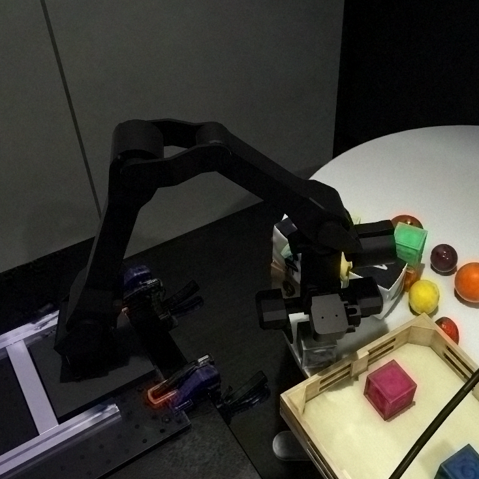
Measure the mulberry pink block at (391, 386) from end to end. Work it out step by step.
Physical size ≈ 7.4 cm
Edge pixels: (371, 404), (407, 374)
Apparent size = √((407 − 371)² + (404 − 374)²) = 47 px
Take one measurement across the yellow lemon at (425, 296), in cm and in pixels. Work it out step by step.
Physical size ≈ 5.3 cm
Edge pixels: (408, 296), (439, 296)
Apparent size = 439 − 408 = 31 px
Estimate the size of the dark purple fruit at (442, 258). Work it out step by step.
Physical size ≈ 5.1 cm
Edge pixels: (430, 258), (458, 258)
Apparent size = 458 − 430 = 28 px
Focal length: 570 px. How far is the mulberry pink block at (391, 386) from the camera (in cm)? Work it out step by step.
Distance from the camera = focal length × physical size ÷ apparent size = 570 × 7.4 ÷ 47 = 89.7 cm
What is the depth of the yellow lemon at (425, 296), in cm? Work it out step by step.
Distance from the camera = focal length × physical size ÷ apparent size = 570 × 5.3 ÷ 31 = 97.5 cm
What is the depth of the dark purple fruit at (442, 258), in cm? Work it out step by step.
Distance from the camera = focal length × physical size ÷ apparent size = 570 × 5.1 ÷ 28 = 103.8 cm
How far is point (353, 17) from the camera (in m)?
2.06
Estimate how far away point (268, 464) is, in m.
1.56
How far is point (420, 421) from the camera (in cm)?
86.0
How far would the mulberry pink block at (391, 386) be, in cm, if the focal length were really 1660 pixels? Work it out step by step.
Distance from the camera = focal length × physical size ÷ apparent size = 1660 × 7.4 ÷ 47 = 261.4 cm
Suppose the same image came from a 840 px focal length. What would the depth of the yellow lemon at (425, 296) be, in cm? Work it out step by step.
Distance from the camera = focal length × physical size ÷ apparent size = 840 × 5.3 ÷ 31 = 143.6 cm
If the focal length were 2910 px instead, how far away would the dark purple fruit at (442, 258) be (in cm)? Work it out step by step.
Distance from the camera = focal length × physical size ÷ apparent size = 2910 × 5.1 ÷ 28 = 530.0 cm
